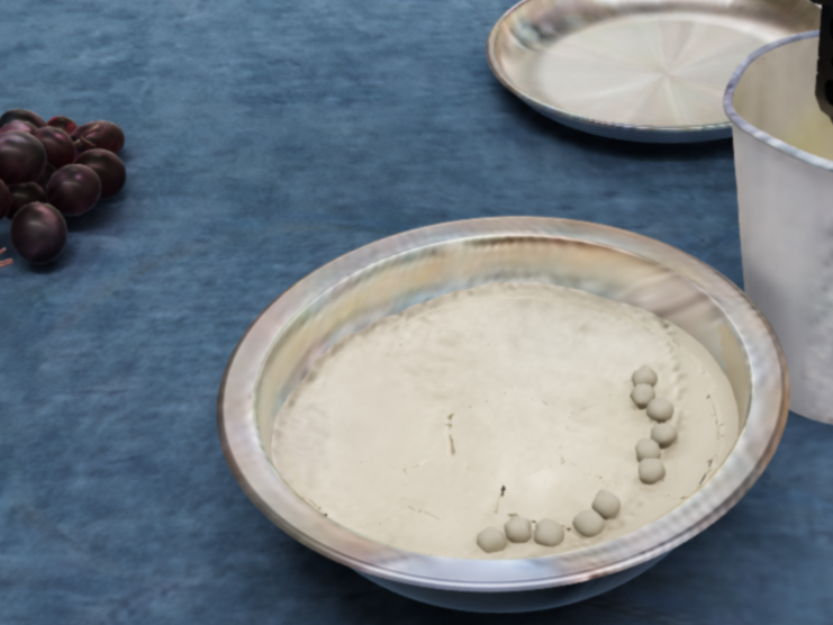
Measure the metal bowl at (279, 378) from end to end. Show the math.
True size ≈ 13.2 cm
Opposite edges: (216, 414), (787, 414)
Apparent size = 787 - 216 = 571 px
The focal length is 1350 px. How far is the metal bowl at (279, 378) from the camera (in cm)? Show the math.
Depth = focal length × true size / apparent size = 1350 × 13.2 / 571 = 31.2 cm
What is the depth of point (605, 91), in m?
0.52
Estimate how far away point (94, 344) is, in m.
0.41
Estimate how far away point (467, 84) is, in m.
0.53
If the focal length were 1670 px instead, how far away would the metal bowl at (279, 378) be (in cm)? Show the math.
Depth = focal length × true size / apparent size = 1670 × 13.2 / 571 = 38.6 cm
